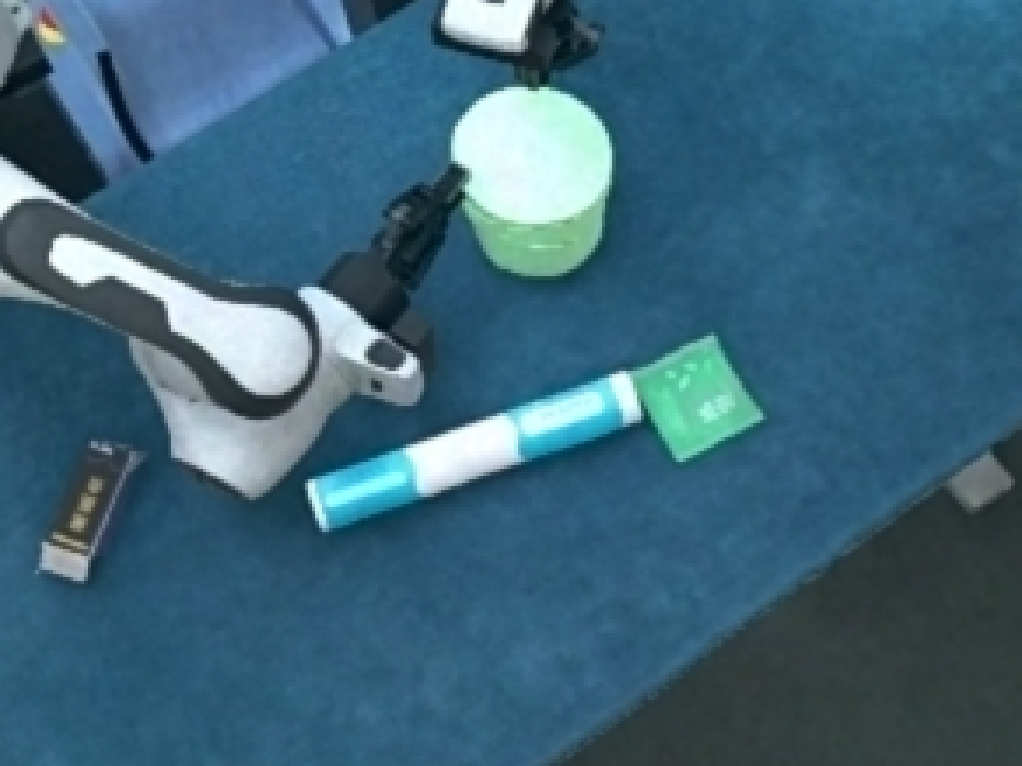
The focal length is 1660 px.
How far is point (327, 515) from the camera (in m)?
1.44
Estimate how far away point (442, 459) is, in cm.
144.7
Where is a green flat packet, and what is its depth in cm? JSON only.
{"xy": [684, 396], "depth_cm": 149.7}
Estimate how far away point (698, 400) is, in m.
1.49
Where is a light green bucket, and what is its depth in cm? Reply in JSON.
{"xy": [519, 250], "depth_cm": 150.7}
